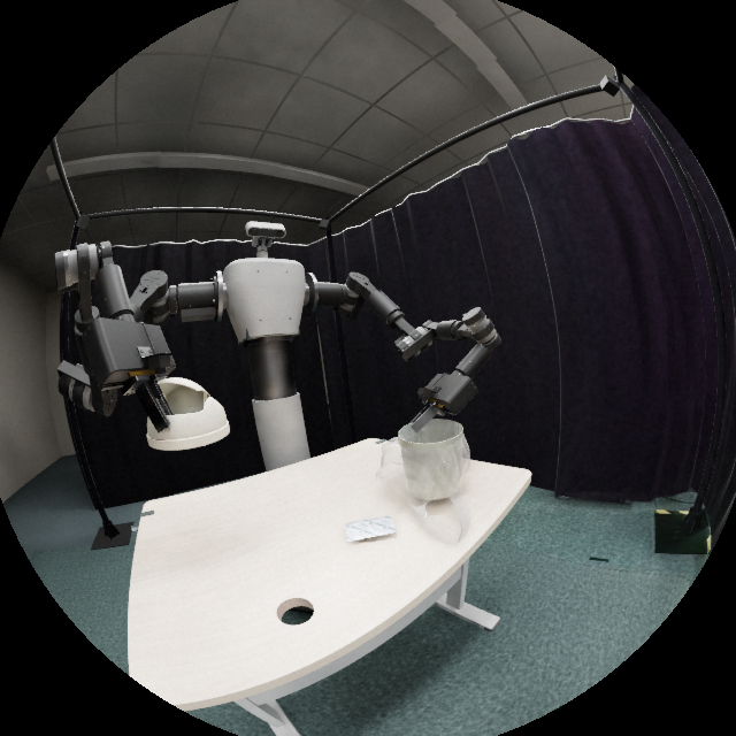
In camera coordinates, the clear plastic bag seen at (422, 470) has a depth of 454 mm.
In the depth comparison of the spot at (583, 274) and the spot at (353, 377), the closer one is the spot at (583, 274).
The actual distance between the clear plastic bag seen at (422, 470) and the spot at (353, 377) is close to 2017 mm.
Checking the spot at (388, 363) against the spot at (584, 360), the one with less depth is the spot at (584, 360).
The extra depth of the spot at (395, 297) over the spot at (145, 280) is 1536 mm.
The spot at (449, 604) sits 670 mm from the camera.
